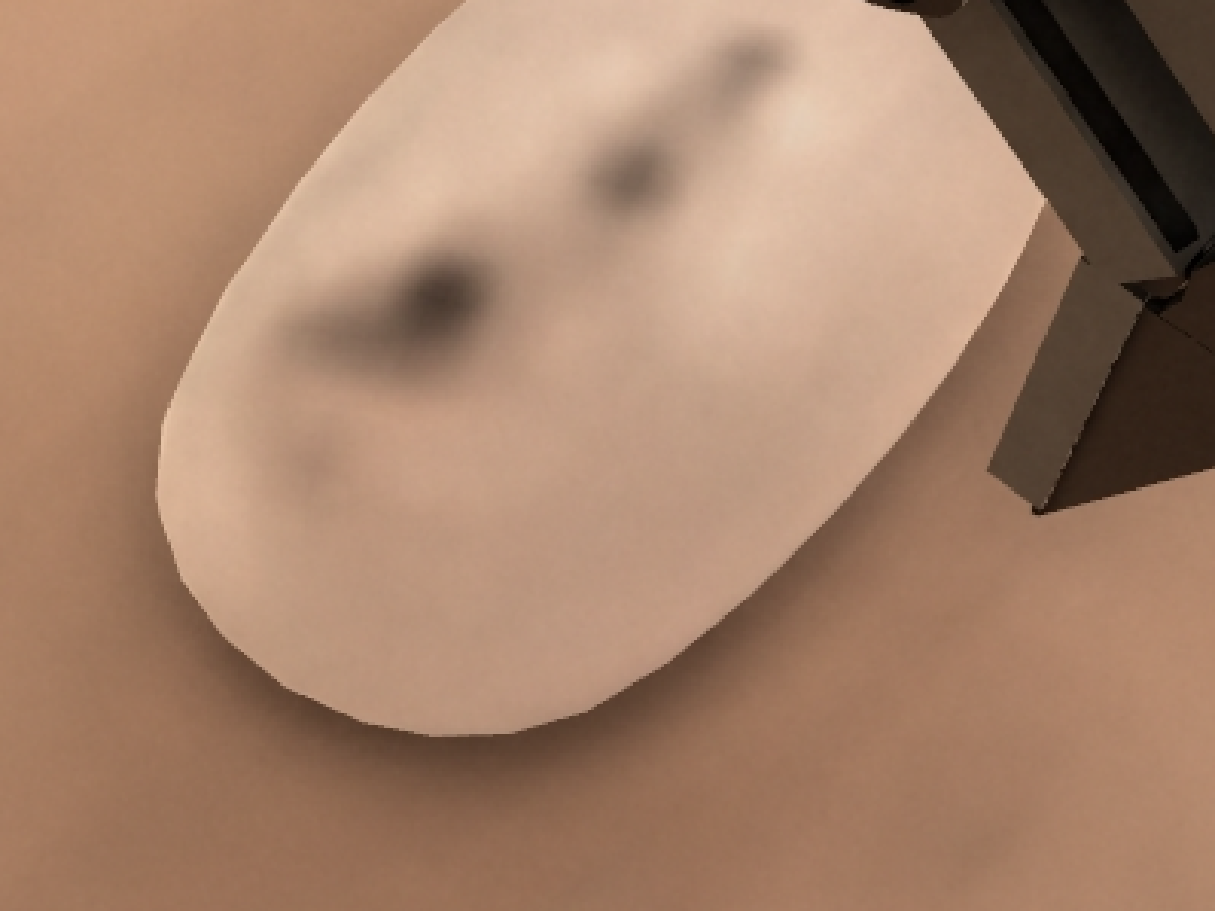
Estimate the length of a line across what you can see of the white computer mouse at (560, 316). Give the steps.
Physical size ≈ 6.0 cm
Opposite edges: (344, 128), (810, 535)
Size in pixels = √((810 - 344)² + (535 - 128)²) = 619 px
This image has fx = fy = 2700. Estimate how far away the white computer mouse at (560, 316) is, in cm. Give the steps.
Distance = focal length · physical size / size in pixels = 2700 · 6.0 / 619 = 26.2 cm
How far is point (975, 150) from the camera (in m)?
0.266
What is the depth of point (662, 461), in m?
0.244
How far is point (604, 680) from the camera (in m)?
0.253
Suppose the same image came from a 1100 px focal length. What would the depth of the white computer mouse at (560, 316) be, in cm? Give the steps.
Distance = focal length · physical size / size in pixels = 1100 · 6.0 / 619 = 10.7 cm
